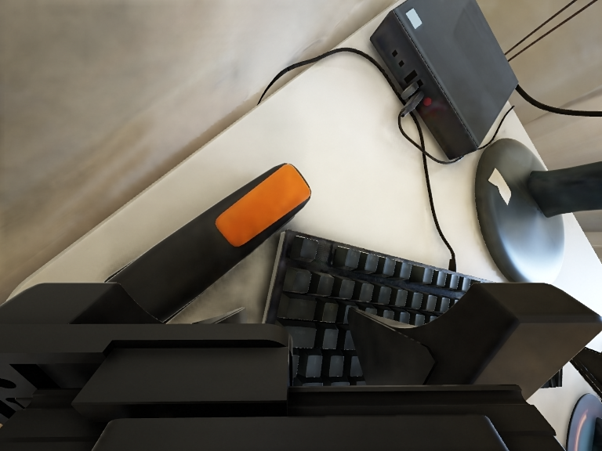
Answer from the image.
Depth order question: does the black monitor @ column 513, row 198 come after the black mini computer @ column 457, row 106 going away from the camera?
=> Yes.
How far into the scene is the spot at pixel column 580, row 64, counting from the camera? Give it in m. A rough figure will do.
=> Approximately 0.60 m.
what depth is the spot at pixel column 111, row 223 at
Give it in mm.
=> Approximately 136 mm.
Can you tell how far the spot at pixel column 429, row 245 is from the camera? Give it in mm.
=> Approximately 252 mm.
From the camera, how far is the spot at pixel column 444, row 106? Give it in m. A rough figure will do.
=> Approximately 0.24 m.
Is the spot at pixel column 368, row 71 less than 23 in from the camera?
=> Yes.
